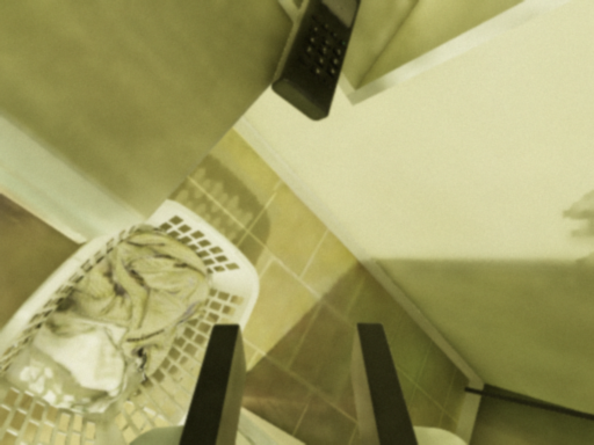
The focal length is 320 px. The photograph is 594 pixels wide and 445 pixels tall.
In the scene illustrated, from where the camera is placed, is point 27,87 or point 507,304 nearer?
point 27,87

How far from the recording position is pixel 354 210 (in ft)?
3.957

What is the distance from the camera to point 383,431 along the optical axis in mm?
63

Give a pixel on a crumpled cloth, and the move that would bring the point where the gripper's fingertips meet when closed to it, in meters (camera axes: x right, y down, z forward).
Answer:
(176, 289), offset (-0.331, 0.148, 0.796)

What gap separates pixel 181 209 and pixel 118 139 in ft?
1.963

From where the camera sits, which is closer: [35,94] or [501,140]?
[35,94]

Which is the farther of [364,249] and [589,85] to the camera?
[364,249]

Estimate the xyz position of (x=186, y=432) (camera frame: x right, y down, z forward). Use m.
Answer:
(-0.021, 0.041, 0.063)

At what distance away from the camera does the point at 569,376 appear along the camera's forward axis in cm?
136.7

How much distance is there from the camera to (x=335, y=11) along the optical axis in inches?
10.76

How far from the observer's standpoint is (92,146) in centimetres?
19.0

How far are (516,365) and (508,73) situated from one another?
1.484 m

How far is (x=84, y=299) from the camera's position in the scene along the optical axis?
778mm

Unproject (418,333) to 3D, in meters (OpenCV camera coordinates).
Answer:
(0.639, 0.584, 1.705)

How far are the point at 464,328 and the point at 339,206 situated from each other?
87.3 cm

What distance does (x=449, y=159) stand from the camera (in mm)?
821

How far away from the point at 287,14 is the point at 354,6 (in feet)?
0.198

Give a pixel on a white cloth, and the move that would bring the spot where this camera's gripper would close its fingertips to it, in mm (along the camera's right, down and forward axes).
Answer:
[72,341], offset (-529, 244, 667)

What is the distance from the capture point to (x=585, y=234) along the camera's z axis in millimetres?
794
